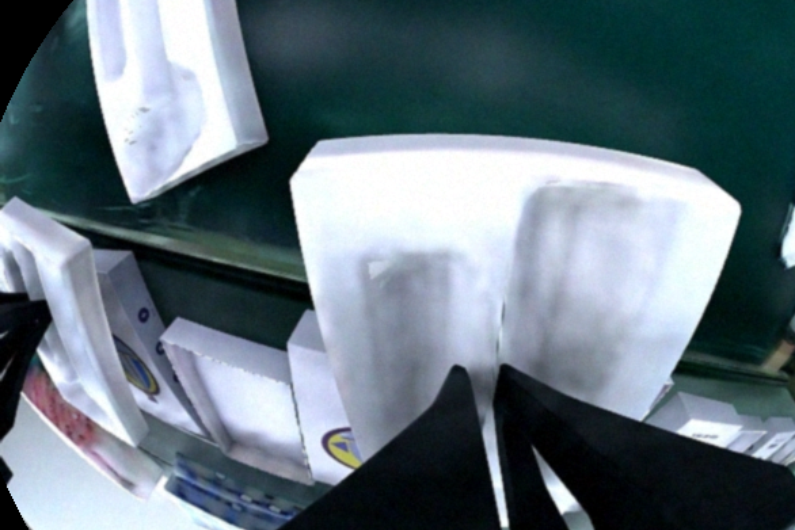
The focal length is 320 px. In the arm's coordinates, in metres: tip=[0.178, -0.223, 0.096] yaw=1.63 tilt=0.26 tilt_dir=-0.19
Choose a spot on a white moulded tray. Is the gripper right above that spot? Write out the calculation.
White moulded tray: pixel (92, 388)
Spot straight below the gripper: (471, 249)
Gap right in the picture ≈ -0.228 m
Gap up in the picture ≈ -0.043 m
Picture right, in the arm's axes = (cos(yaw), sin(yaw)) = (cos(1.63), sin(1.63)) = (-0.059, 0.998)
Picture up, in the arm's axes = (-sin(yaw), cos(yaw)) = (-0.998, -0.059)
Move = gap right × picture right + gap up × picture up = -0.228 × (-0.059, 0.998) + (-0.043) × (-0.998, -0.059) = (0.056, -0.225) m
Goal = tip + move = (0.178, -0.223) + (0.056, -0.225) = (0.234, -0.448) m
Distance to move = √(0.056² + (-0.225)²) = 0.232 m
Lined up (within 0.02 m)? 0.232 ≥ 0.02, so no
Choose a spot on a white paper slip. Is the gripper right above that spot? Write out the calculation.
White paper slip: pixel (794, 241)
Spot straight below the gripper: (471, 249)
Gap right in the picture ≈ 0.235 m
Gap up in the picture ≈ 0.034 m
Picture right, in the arm's axes = (cos(yaw), sin(yaw)) = (cos(1.63), sin(1.63)) = (-0.059, 0.998)
Picture up, in the arm's axes = (-sin(yaw), cos(yaw)) = (-0.998, -0.059)
Move = gap right × picture right + gap up × picture up = 0.235 × (-0.059, 0.998) + 0.034 × (-0.998, -0.059) = (-0.048, 0.233) m
Goal = tip + move = (0.178, -0.223) + (-0.048, 0.233) = (0.130, 0.010) m
Distance to move = √((-0.048)² + 0.233²) = 0.238 m
Lined up (within 0.02 m)? 0.238 ≥ 0.02, so no
